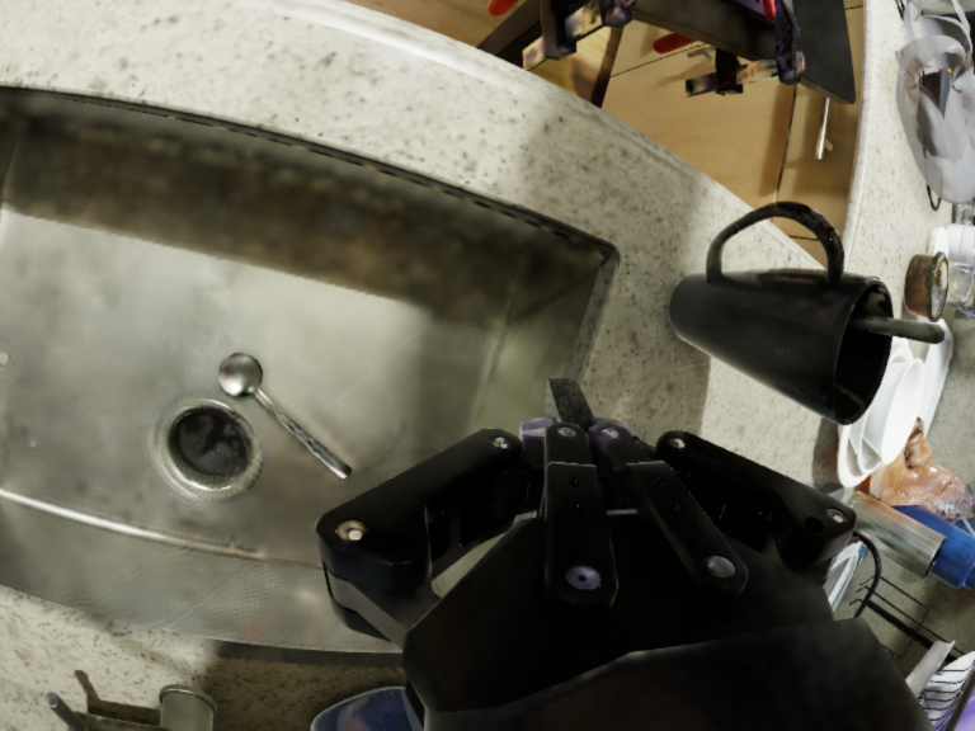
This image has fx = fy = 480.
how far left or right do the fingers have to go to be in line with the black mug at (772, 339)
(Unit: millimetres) right 140
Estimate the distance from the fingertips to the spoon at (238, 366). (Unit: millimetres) 331
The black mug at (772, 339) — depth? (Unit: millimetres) 243
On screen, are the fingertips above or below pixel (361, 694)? above
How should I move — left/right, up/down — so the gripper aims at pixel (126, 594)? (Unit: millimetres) left 348, down 227
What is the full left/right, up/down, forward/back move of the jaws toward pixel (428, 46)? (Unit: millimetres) left 59, up 164, forward 138
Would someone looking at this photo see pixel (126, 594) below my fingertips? yes
